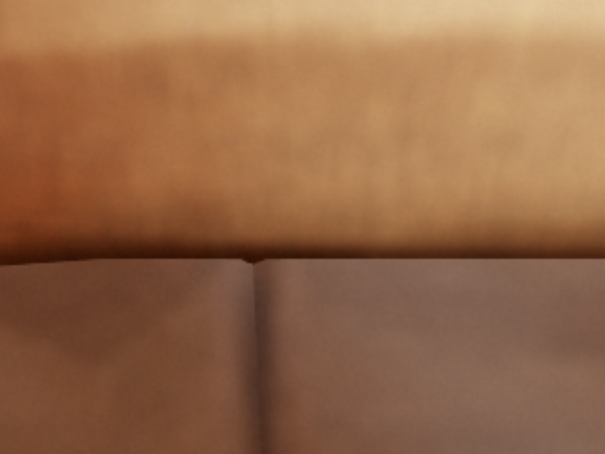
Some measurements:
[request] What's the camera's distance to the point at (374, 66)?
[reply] About 6.5 cm
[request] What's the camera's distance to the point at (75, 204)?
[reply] About 7.0 cm
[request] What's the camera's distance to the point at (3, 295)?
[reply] About 6.3 cm
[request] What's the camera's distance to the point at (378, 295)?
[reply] About 6.4 cm
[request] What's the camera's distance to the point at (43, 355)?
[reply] About 6.0 cm
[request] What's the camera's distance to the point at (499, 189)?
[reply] About 7.1 cm
